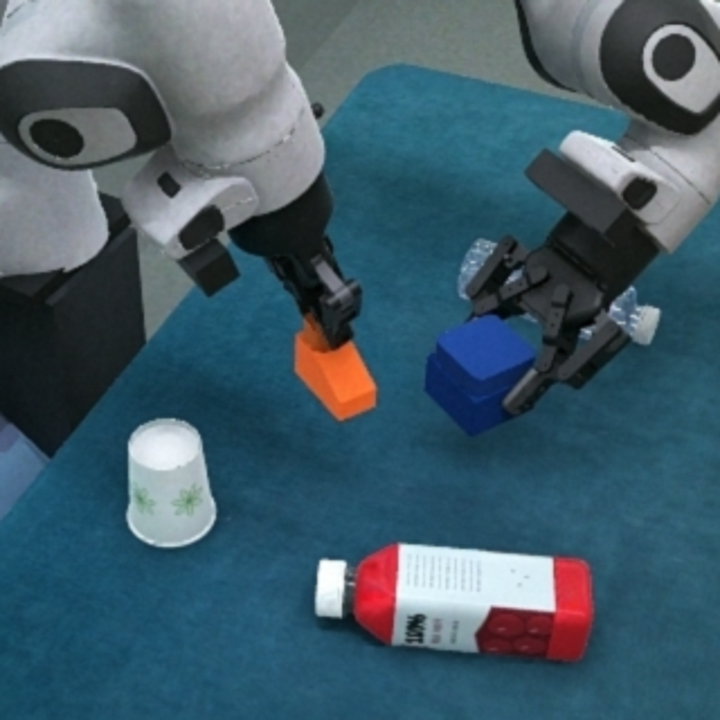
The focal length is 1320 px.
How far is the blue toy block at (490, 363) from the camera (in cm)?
103.6
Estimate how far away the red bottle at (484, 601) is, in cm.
91.5
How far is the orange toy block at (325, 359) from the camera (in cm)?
97.4
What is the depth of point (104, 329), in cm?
134.0
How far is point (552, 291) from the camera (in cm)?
101.8
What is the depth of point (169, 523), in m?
1.00
